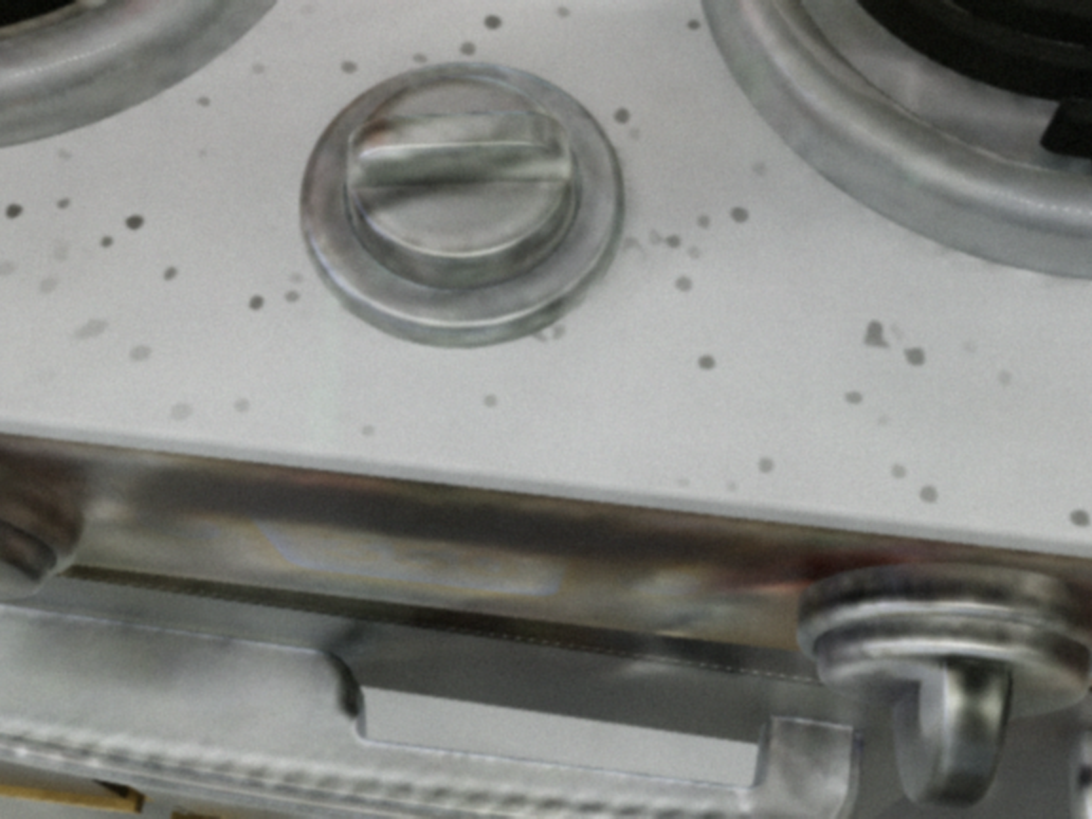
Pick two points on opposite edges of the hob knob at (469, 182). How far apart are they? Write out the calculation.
True span ~ 3.5 cm
Edge pixels: (347, 182), (574, 182)
Span in the image = 574 - 347 = 227 px
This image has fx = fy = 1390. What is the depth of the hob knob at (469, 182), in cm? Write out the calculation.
Depth = focal length * true span / span in the image = 1390 * 3.5 / 227 = 21.4 cm
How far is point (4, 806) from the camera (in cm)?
73.0
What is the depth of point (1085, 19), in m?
0.226
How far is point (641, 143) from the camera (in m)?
0.236
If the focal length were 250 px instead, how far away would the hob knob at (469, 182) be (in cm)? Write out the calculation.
Depth = focal length * true span / span in the image = 250 * 3.5 / 227 = 3.9 cm
